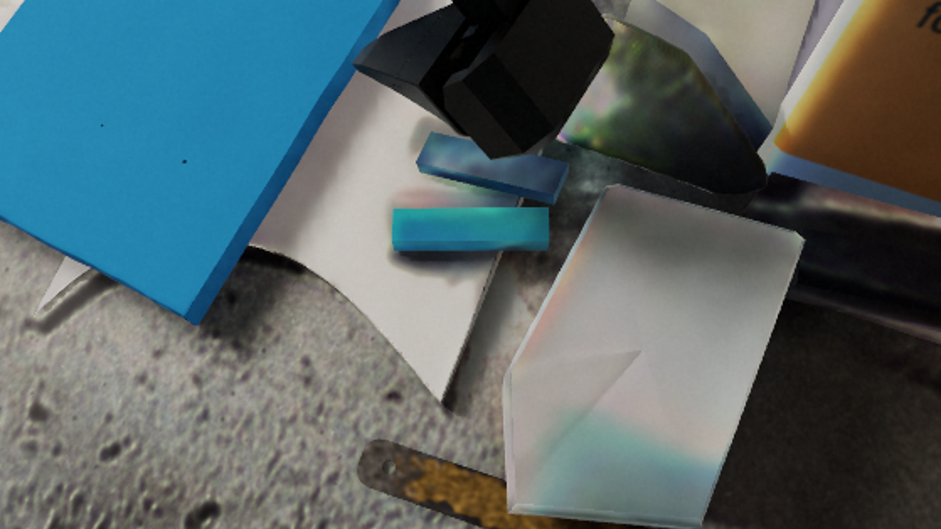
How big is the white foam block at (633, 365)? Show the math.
Actual size ≈ 13.1 cm
Edges: (577, 520), (693, 204)
Apparent size = sqrt((693 - 577)^2 + (520 - 204)^2) = 337 px
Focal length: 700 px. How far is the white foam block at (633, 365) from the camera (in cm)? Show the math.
Depth = focal length * actual size / apparent size = 700 * 13.1 / 337 = 27.2 cm
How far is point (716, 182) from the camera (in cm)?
30.5
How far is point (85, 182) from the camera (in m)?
0.356
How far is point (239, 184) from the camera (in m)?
0.348
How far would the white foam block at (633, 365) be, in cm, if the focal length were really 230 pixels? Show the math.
Depth = focal length * actual size / apparent size = 230 * 13.1 / 337 = 8.9 cm
